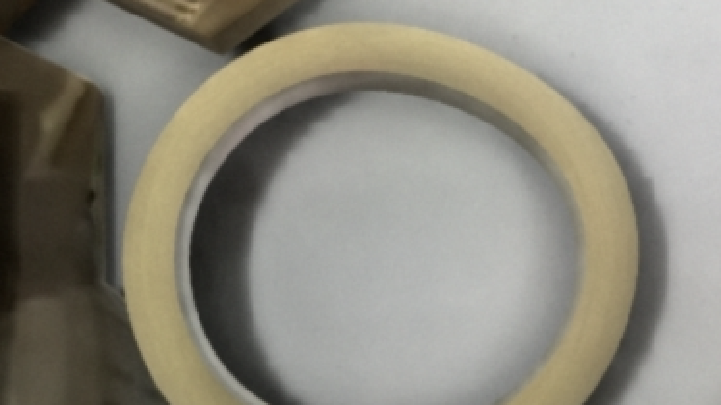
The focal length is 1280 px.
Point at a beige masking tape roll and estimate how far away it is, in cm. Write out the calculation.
Location: (346, 54)
Edge pixels: (123, 260), (638, 260)
Apparent size = 638 − 123 = 515 px
Real size ≈ 10.1 cm
Distance = focal length × real size / apparent size = 1280 × 10.1 / 515 = 25.1 cm
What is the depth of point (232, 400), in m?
0.24
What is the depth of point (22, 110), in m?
0.26
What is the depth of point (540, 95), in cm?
25.8
